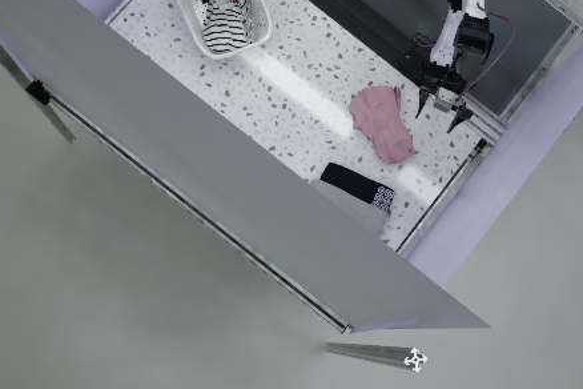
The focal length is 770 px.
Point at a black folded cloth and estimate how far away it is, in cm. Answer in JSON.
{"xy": [372, 196], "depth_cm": 231.0}
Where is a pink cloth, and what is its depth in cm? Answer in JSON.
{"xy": [384, 115], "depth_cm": 232.3}
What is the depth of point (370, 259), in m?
1.188
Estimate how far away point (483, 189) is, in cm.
187.6
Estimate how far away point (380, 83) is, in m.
2.408
